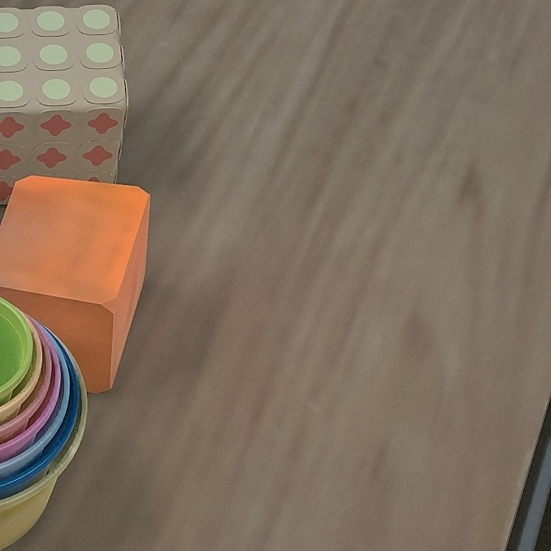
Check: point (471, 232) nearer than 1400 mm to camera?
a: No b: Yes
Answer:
b
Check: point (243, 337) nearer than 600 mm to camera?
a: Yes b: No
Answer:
b
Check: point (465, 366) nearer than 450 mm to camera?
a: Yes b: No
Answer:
b
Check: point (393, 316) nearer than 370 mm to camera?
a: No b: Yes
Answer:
a
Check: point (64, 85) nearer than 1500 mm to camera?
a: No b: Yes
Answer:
b
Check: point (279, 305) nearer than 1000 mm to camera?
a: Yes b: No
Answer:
a
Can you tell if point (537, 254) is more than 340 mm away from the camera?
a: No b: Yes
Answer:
b
